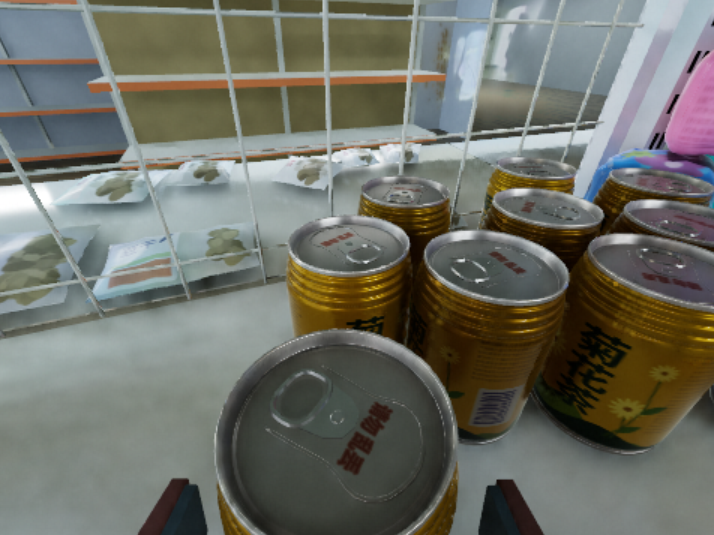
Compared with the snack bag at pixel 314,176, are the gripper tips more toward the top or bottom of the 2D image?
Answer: Bottom.
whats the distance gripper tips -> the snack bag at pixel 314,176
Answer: Roughly 37.2 cm.
